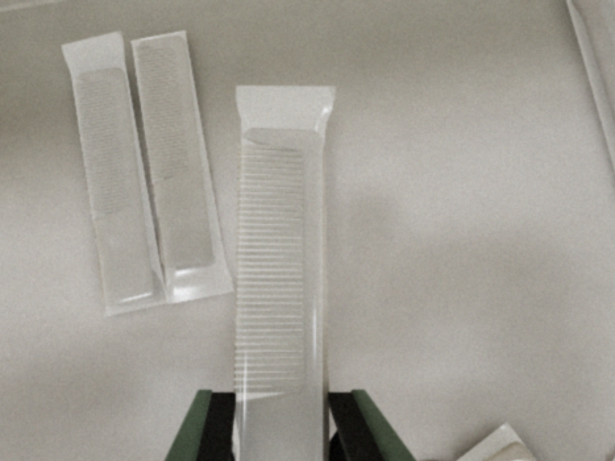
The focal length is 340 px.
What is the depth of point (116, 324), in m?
0.183
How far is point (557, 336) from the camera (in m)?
0.182
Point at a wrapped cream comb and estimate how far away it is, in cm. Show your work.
Position in the image: (298, 349)
Edge pixels: (235, 279), (327, 280)
Apparent size = sqrt((327 - 235)^2 + (280 - 279)^2) = 92 px
True size: about 3.0 cm
Depth = focal length * true size / apparent size = 340 * 3.0 / 92 = 11.1 cm
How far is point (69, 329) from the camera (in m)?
0.183
